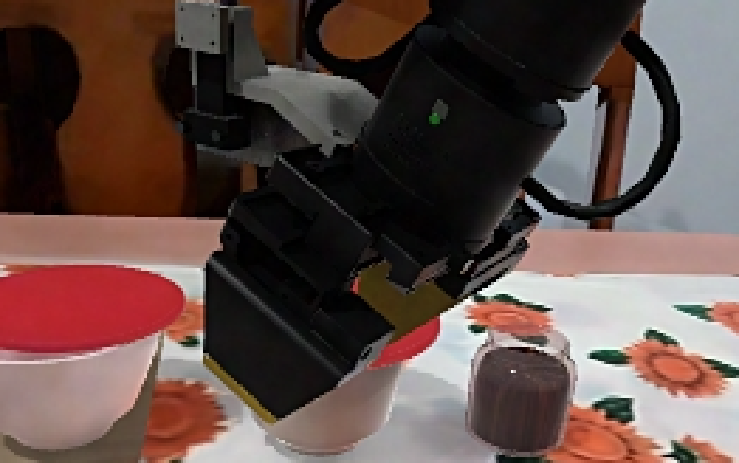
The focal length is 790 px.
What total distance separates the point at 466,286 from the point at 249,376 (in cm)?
8.1

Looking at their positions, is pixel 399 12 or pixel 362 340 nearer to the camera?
pixel 362 340

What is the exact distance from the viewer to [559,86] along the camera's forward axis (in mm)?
239

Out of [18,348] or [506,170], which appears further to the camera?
[18,348]

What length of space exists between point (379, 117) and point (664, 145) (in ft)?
0.293

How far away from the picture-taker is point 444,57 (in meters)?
0.254

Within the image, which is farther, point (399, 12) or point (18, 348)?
point (399, 12)

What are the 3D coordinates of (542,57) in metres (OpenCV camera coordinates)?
(0.050, -0.048, 0.233)

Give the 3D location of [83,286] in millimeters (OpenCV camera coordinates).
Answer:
(-174, 36, 493)

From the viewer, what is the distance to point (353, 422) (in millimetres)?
444

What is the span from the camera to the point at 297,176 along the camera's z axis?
0.821 ft

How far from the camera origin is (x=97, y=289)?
490 millimetres

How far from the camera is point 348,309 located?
0.824 feet

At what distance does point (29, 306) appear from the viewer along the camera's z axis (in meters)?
0.460

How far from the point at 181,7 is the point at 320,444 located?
0.254 metres

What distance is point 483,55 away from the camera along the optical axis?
9.28 inches

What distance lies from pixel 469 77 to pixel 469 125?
0.052ft
